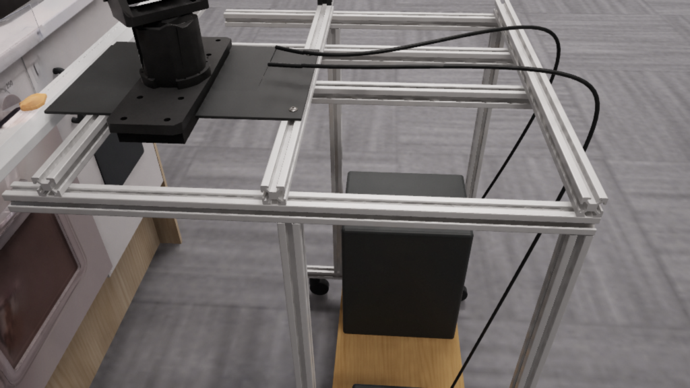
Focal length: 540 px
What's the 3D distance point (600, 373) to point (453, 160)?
Estimated: 73.3 centimetres.

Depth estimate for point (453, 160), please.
Somewhere near 158.6 centimetres.

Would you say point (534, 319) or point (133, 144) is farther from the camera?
That's point (133, 144).

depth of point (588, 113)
Depth: 179.4 centimetres.

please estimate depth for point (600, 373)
Looks like 102.6 centimetres.

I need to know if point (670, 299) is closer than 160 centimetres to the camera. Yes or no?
Yes

